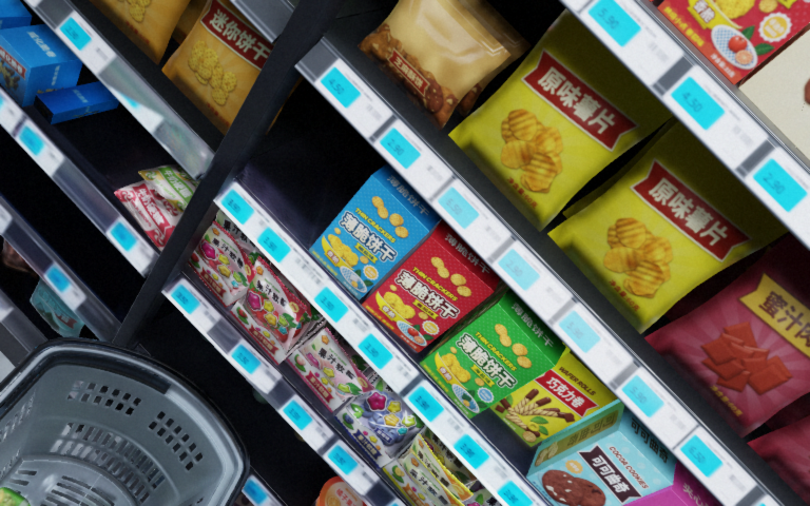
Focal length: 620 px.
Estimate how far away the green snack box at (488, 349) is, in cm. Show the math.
Actual span ≈ 9.6 cm
Endpoints: (466, 321), (518, 388)
Span in the image = √((518 - 466)² + (388 - 321)²) = 85 px
Distance = focal length · actual span / span in the image = 620 · 9.6 / 85 = 70.0 cm
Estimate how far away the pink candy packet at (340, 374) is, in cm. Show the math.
Actual span ≈ 10.0 cm
Endpoints: (313, 339), (357, 395)
Span in the image = √((357 - 313)² + (395 - 339)²) = 71 px
Distance = focal length · actual span / span in the image = 620 · 10.0 / 71 = 87.3 cm
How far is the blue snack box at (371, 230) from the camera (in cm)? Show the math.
Actual span ≈ 8.9 cm
Endpoints: (346, 204), (400, 259)
Span in the image = √((400 - 346)² + (259 - 204)²) = 77 px
Distance = focal length · actual span / span in the image = 620 · 8.9 / 77 = 71.7 cm
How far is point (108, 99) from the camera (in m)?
1.001
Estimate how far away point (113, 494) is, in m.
1.190
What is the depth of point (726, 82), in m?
0.490
